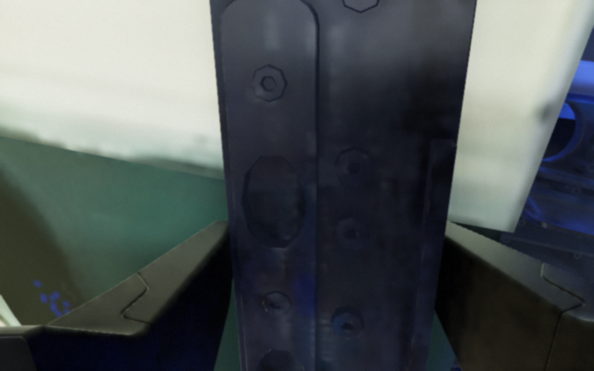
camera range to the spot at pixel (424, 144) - 8.4 centimetres.
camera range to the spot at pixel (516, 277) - 7.1 centimetres.
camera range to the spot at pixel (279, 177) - 9.1 centimetres.
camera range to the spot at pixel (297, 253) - 9.4 centimetres.
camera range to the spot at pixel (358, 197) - 9.0 centimetres.
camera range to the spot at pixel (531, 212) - 20.8 centimetres.
